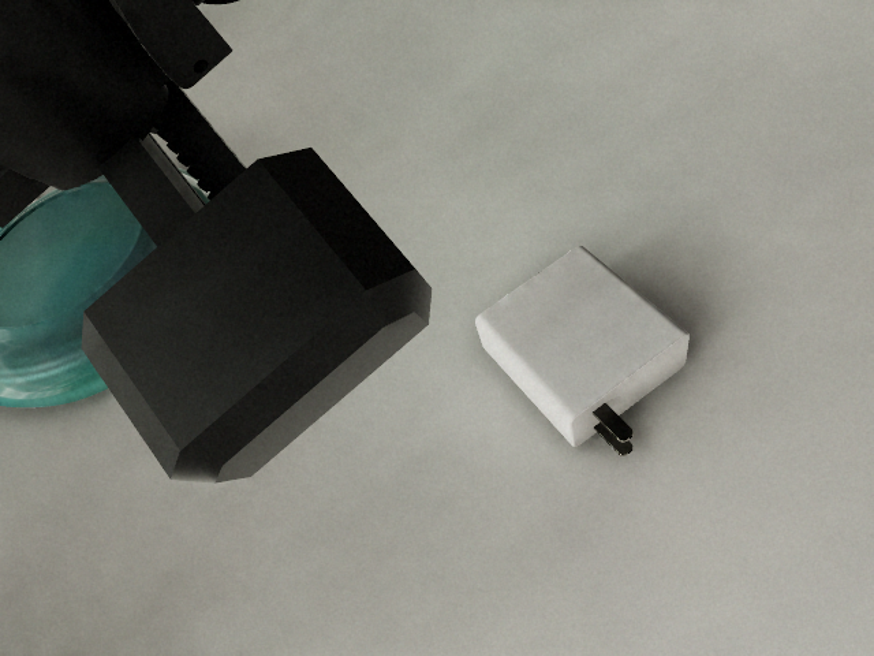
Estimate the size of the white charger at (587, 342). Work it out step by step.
True size: about 6.6 cm
Edges: (529, 279), (639, 399)
Size in the image = sqrt((639 - 529)^2 + (399 - 279)^2) = 163 px
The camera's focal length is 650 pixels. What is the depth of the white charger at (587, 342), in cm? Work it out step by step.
Depth = focal length * true size / size in the image = 650 * 6.6 / 163 = 26.3 cm
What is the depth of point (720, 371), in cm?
26.2
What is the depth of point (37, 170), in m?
0.13
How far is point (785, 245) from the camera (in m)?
0.29
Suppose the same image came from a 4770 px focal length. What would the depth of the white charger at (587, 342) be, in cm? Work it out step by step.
Depth = focal length * true size / size in the image = 4770 * 6.6 / 163 = 193.1 cm
